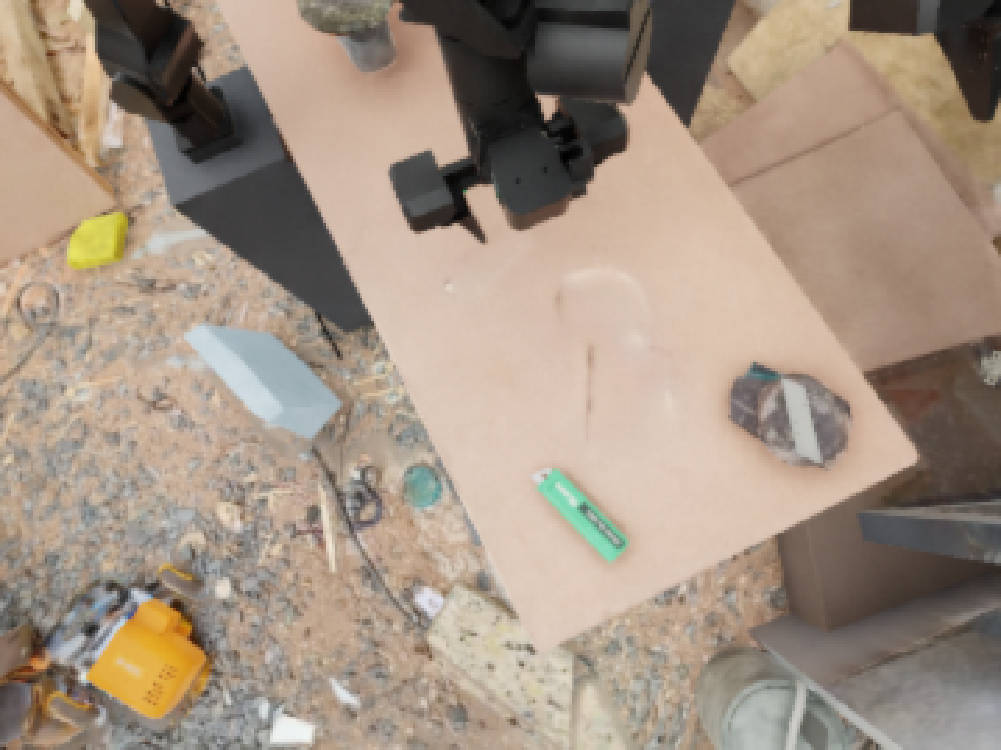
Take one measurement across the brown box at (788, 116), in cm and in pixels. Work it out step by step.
Real span ≈ 13.5 cm
Endpoints: (771, 92), (814, 153)
Span in pixels = √((814 - 771)² + (153 - 92)²) = 75 px
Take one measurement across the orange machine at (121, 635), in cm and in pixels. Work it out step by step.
Real span ≈ 23.2 cm
Endpoints: (109, 574), (137, 710)
Span in pixels = √((137 - 109)² + (710 - 574)²) = 139 px
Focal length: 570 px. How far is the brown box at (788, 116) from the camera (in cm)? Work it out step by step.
Distance from the camera = focal length · real span / span in pixels = 570 · 13.5 / 75 = 102.6 cm
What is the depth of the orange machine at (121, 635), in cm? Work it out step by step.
Distance from the camera = focal length · real span / span in pixels = 570 · 23.2 / 139 = 95.1 cm
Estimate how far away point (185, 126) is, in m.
0.587
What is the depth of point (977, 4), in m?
0.284
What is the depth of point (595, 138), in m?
0.430
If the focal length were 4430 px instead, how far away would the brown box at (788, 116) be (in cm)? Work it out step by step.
Distance from the camera = focal length · real span / span in pixels = 4430 · 13.5 / 75 = 797.4 cm
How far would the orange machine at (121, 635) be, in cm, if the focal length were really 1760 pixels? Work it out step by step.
Distance from the camera = focal length · real span / span in pixels = 1760 · 23.2 / 139 = 293.8 cm
